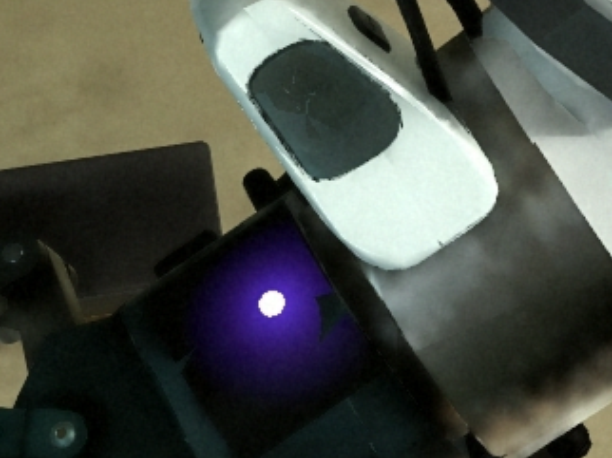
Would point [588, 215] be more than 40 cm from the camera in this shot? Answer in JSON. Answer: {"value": true}
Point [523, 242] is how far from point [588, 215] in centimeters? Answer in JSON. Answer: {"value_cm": 1.5}
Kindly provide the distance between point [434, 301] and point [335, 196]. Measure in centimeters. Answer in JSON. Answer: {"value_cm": 3.1}
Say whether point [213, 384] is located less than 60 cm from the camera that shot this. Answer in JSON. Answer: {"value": false}
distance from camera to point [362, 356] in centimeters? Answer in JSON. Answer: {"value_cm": 88.8}
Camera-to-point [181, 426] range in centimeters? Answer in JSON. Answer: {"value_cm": 89.4}
